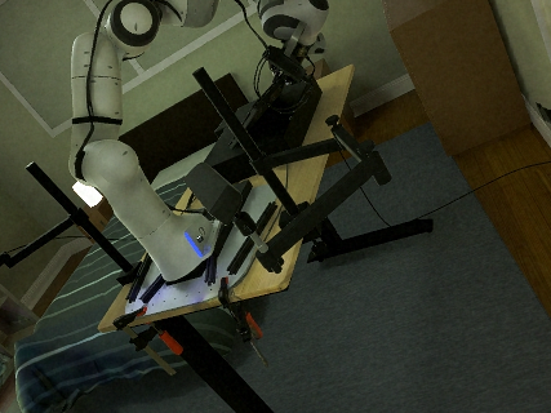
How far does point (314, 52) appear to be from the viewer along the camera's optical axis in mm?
1444

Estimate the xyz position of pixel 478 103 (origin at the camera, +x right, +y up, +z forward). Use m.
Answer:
(1.039, 0.526, 2.509)

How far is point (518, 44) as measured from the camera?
213.1cm

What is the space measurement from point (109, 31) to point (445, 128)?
1.945 m

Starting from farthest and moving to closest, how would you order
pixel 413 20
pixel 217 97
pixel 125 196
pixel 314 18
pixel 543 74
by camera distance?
pixel 413 20
pixel 543 74
pixel 314 18
pixel 125 196
pixel 217 97

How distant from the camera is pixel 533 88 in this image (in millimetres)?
2217

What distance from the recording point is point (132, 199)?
1168 mm

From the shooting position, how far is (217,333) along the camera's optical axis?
2332 mm

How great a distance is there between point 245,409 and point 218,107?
988 mm

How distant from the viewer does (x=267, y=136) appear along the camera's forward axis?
1589mm

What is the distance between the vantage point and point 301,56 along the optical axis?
1432mm

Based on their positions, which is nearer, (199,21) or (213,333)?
(199,21)

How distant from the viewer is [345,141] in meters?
0.917

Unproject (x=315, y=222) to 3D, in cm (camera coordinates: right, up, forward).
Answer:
(6.0, -2.4, 73.6)

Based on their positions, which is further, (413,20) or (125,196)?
(413,20)

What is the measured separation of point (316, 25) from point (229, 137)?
59.7cm

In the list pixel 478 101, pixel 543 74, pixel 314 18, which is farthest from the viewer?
pixel 478 101

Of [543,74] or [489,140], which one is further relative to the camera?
[489,140]

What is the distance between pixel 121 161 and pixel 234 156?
22.24 inches

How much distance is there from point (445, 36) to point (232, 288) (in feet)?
5.909

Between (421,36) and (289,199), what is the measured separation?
155.8 cm

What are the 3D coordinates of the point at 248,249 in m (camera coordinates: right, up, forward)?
(-0.068, -0.109, 1.250)

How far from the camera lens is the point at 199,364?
1472 mm
